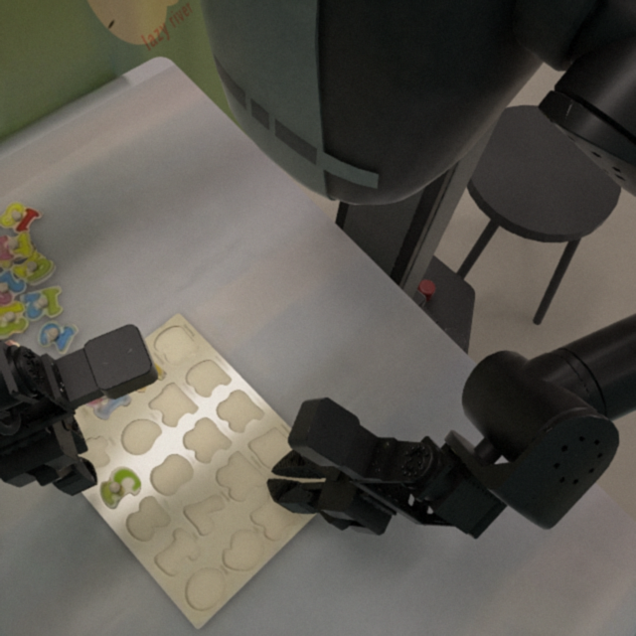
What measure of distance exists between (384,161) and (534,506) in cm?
29.0

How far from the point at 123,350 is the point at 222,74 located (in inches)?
9.94

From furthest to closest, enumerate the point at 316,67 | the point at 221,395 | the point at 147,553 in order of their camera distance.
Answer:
1. the point at 221,395
2. the point at 147,553
3. the point at 316,67

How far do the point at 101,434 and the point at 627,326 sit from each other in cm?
56.4

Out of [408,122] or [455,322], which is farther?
[455,322]

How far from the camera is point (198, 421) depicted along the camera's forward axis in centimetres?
84.0

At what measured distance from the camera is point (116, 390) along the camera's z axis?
0.576 m

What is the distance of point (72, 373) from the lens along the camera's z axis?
22.59 inches

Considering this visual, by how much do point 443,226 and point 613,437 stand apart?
22.17 inches

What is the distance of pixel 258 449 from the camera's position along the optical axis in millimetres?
833

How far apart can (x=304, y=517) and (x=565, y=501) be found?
329 millimetres

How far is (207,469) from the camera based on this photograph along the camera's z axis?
814 mm

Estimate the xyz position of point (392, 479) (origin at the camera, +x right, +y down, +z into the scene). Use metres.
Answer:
(0.062, 0.134, 0.599)

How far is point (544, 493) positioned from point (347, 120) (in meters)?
0.317

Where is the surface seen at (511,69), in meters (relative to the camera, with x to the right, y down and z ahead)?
(0.126, -0.162, 0.469)

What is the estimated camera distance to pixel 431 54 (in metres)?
0.446

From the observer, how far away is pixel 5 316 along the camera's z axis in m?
0.860

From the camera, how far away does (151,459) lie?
81.3cm

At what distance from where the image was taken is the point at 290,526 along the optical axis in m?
0.797

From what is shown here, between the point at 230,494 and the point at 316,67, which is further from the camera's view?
the point at 230,494

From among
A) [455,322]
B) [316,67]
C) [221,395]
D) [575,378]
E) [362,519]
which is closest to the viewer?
[316,67]

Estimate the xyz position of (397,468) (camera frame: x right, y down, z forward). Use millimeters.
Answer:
(66, 126, 602)

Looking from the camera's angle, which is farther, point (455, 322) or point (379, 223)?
point (455, 322)
